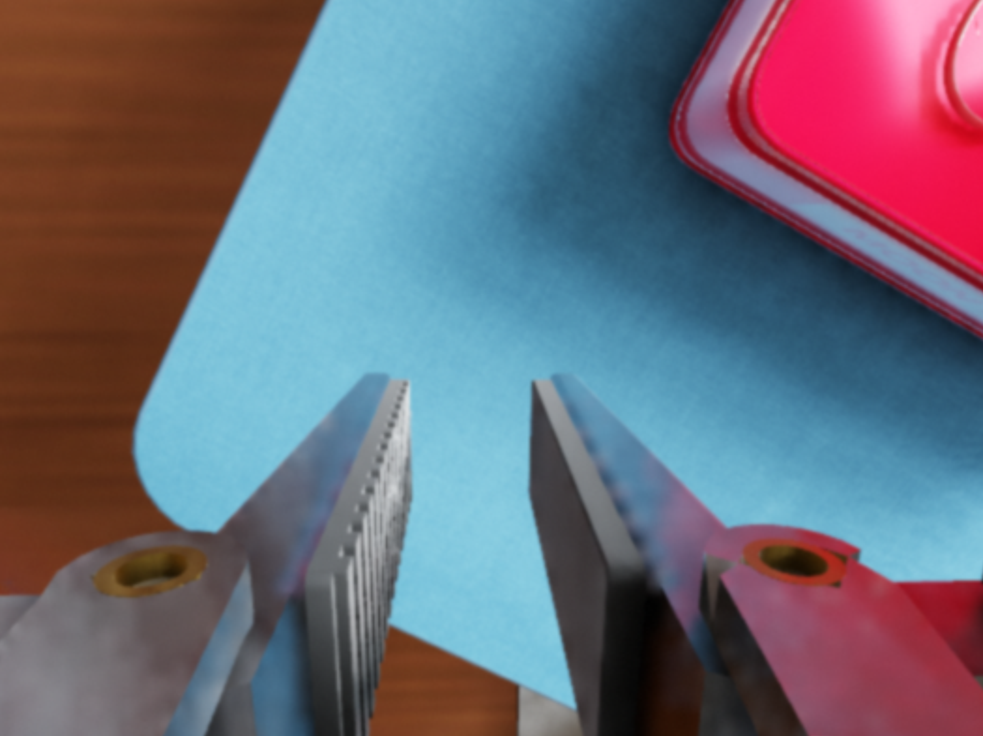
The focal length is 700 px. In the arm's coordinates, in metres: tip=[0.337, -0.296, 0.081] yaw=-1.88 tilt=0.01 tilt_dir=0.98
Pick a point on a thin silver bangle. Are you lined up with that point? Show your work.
Thin silver bangle: pixel (950, 66)
Where the gripper would land: (470, 315)
Gap right in the image ≈ 0.154 m
Gap up in the image ≈ 0.083 m
Image right, in the arm's axes = (cos(yaw), sin(yaw)) = (cos(-1.88), sin(-1.88)) = (-0.304, -0.953)
Image up, in the arm's axes = (-sin(yaw), cos(yaw)) = (0.953, -0.304)
Move = gap right × image right + gap up × image up = 0.154 × (-0.304, -0.953) + 0.083 × (0.953, -0.304) = (0.032, -0.172) m
Target = tip + move = (0.337, -0.296) + (0.032, -0.172) = (0.369, -0.468) m
Length of the move = √(0.032² + (-0.172)²) = 0.175 m
Lined up (within 0.02 m)? 0.175 ≥ 0.02, so no
